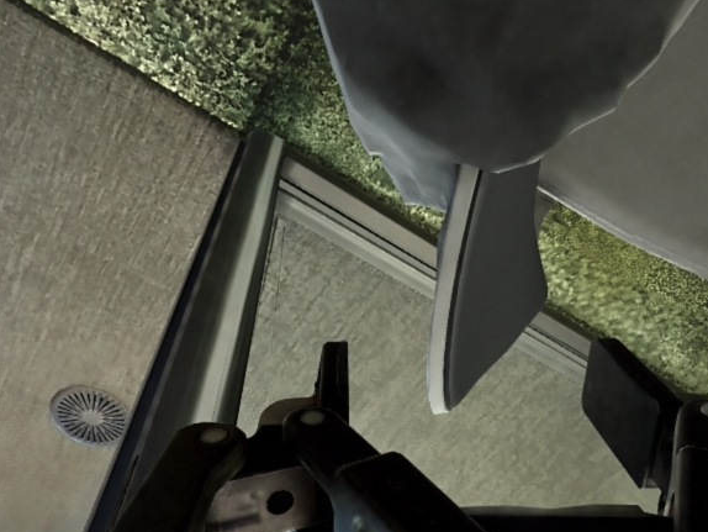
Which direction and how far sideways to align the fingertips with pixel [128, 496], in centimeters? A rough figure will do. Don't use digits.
Twenty centimetres to the left
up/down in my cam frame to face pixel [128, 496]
Down
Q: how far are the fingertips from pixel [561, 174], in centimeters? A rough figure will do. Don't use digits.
Forty-four centimetres
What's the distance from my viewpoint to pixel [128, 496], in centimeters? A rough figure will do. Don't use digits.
Forty-nine centimetres
